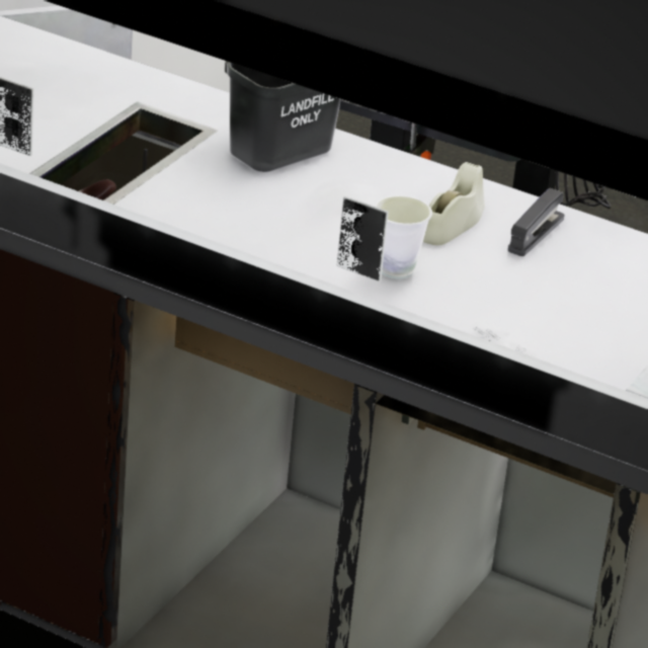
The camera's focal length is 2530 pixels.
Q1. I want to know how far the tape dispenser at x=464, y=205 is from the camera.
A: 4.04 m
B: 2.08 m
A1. A

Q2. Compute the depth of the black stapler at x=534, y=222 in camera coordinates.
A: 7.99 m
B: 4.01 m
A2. B

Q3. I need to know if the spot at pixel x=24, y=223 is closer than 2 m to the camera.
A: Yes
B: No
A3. B

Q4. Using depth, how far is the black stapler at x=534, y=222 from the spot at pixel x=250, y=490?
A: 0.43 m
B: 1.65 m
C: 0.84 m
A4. C

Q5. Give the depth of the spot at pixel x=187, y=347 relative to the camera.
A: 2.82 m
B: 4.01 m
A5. B

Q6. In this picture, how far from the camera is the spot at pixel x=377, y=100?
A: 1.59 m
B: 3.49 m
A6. B

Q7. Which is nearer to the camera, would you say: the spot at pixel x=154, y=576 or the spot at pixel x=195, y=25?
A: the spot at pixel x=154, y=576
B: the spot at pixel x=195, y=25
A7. B

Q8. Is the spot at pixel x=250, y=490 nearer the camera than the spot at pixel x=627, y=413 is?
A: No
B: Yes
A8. A

